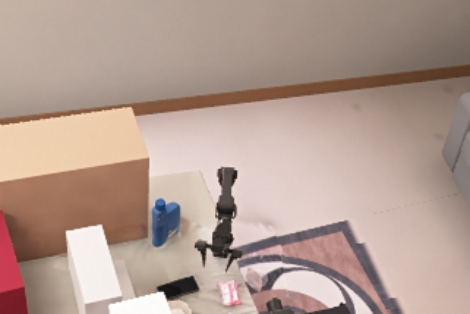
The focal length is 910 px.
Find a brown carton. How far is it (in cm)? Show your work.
Position in the image: (59, 163)
Edge pixels: (41, 120), (60, 255)
Size in the image = sqrt((60 - 41)^2 + (255 - 120)^2) = 136 px
True size ≈ 56.3 cm
Distance from the camera = focal length * true size / size in the image = 910 * 56.3 / 136 = 376.7 cm
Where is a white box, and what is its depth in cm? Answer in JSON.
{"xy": [94, 302], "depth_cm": 312.5}
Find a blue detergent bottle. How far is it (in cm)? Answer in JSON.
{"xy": [161, 214], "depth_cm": 368.8}
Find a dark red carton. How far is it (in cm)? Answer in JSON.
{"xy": [2, 291], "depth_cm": 315.6}
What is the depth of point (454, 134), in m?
4.96
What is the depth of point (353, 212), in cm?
480.0
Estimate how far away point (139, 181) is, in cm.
359.9
